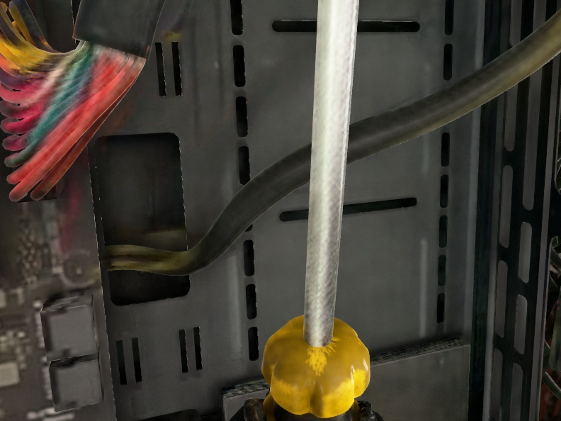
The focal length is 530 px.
Pixel <438, 220> and pixel <540, 198>: which one is nearer to the camera? Pixel <540, 198>, it seems.
When you look at this picture and think about how far things are from the camera, which would you say is nearer, pixel <196, 22> or pixel <321, 139>? Pixel <321, 139> is the nearer one.
Where along the depth axis is pixel <194, 159>, counting from the camera? It's about 0.169 m away.
Let me know the depth of pixel <248, 366>. Somewhere near 0.191 m.
Camera distance of pixel <185, 311>? Estimated at 0.180 m.
